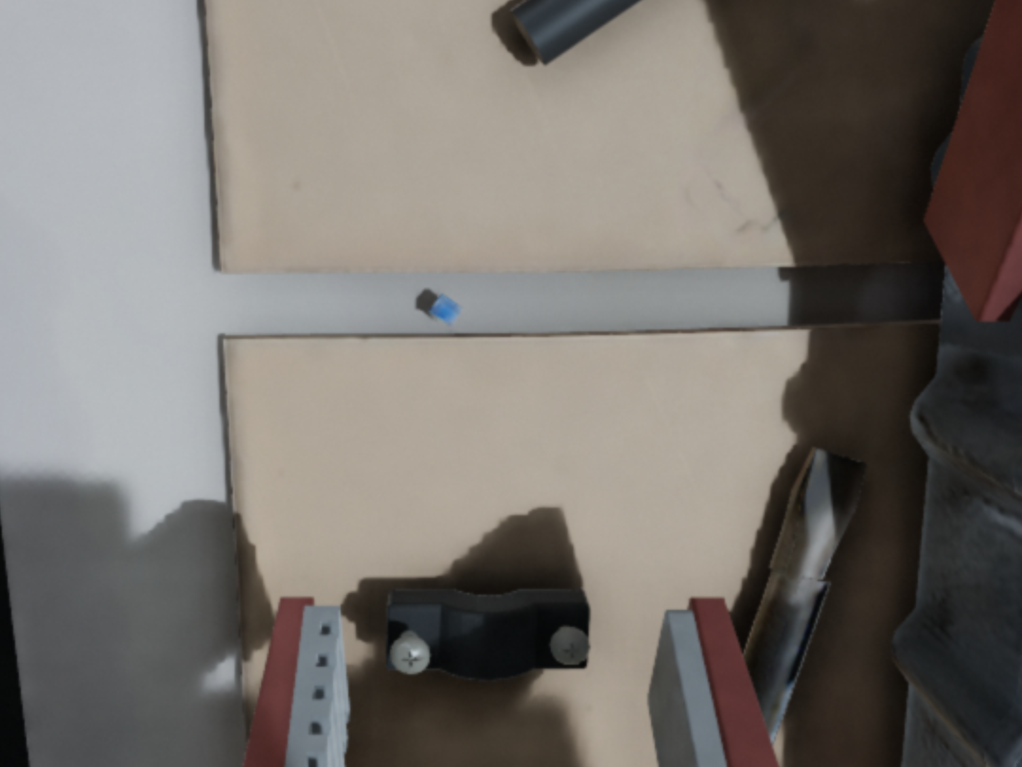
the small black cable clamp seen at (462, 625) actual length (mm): 27
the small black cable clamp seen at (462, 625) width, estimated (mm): 11
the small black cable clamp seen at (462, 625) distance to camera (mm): 143
